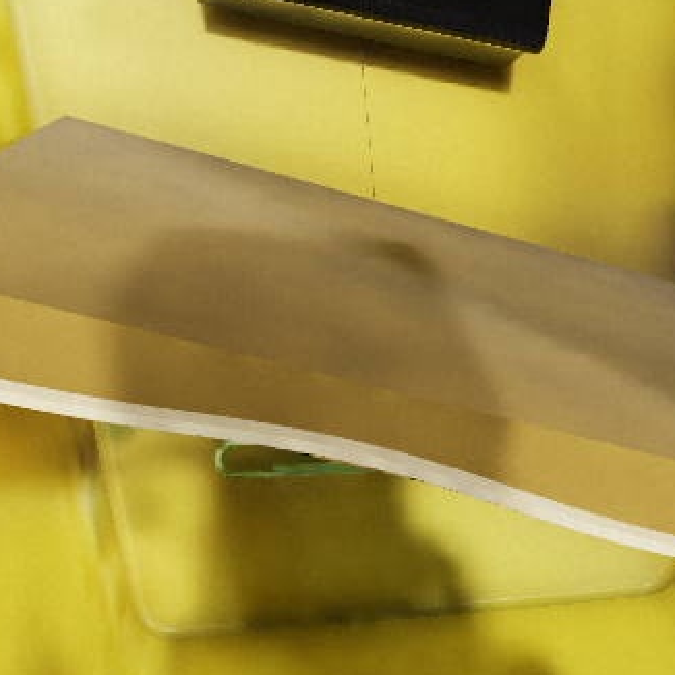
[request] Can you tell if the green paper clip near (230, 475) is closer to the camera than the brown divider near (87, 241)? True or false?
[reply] False.
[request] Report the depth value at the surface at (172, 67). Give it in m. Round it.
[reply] Depth: 0.15 m.
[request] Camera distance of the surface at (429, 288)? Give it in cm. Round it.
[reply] Around 11 cm.
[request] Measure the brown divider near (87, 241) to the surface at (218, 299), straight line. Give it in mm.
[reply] 16 mm
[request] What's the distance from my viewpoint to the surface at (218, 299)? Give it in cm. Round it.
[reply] I'd say 9 cm.
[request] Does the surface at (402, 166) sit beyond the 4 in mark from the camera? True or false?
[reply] True.
